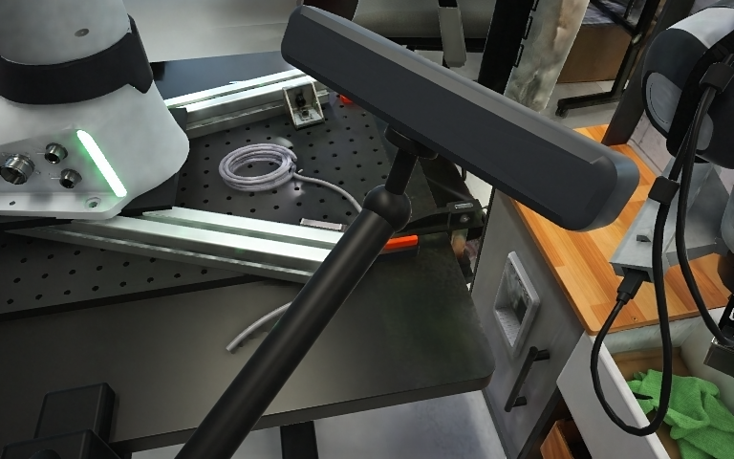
If you measured straight from the grey cable near (268,316) to the spot at (462,403) with a ruler, what would you get in inches?

32.9 in

If you measured straight from the spot at (688,430) to the spot at (716,199) with a ruler, what would you get in inches?

13.7 in

If you measured straight from the spot at (713,248) to the spot at (463,414) with a ruler, what would you get in inches?

33.4 in

If you measured straight from the spot at (161,408) to the spot at (239,159) with a ruler, what would you get in inches?

11.6 in

Given the spot at (161,408) and the spot at (688,430), return the one closer to the camera.

the spot at (161,408)

ok so the spot at (713,248) and the spot at (462,403), which one is further away from the camera in this shot

the spot at (462,403)

How much distance separates the camera from the grey cable near (268,316) in inches?

18.4 in

